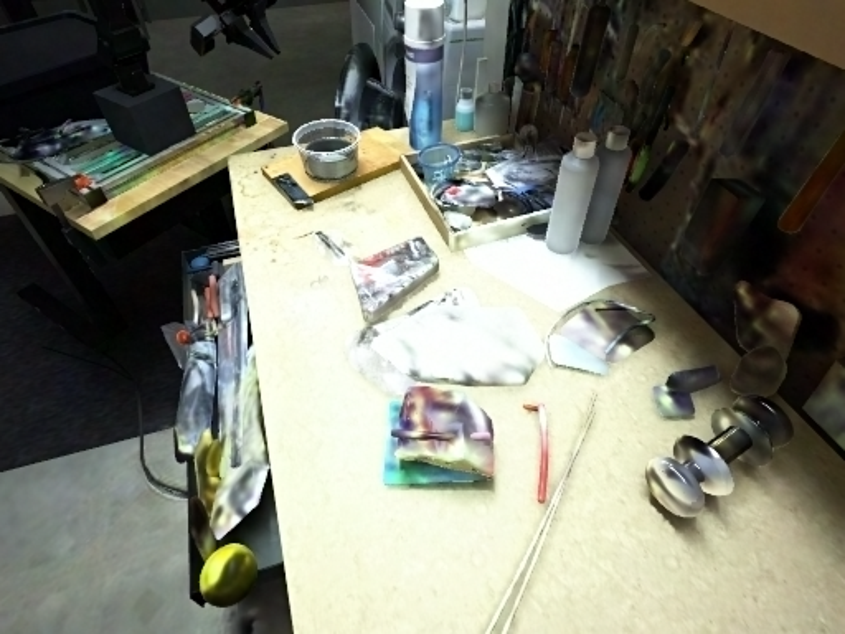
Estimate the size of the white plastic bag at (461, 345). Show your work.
Real span: about 21.6 cm
Opposite edges: (371, 345), (544, 345)
Span in pixels = 544 - 371 = 173 px
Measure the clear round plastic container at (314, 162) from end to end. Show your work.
Real span: about 9.9 cm
Opposite edges: (299, 151), (358, 151)
Span in pixels = 358 - 299 = 59 px
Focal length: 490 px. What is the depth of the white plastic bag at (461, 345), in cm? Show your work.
Depth = focal length * real span / span in pixels = 490 * 21.6 / 173 = 61.2 cm
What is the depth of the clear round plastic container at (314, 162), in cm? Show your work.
Depth = focal length * real span / span in pixels = 490 * 9.9 / 59 = 82.2 cm
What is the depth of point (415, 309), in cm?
67.8
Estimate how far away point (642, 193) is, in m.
0.706
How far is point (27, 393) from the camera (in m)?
1.661
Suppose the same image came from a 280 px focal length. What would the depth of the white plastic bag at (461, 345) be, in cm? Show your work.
Depth = focal length * real span / span in pixels = 280 * 21.6 / 173 = 35.0 cm
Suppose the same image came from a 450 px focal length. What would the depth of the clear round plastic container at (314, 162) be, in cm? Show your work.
Depth = focal length * real span / span in pixels = 450 * 9.9 / 59 = 75.5 cm
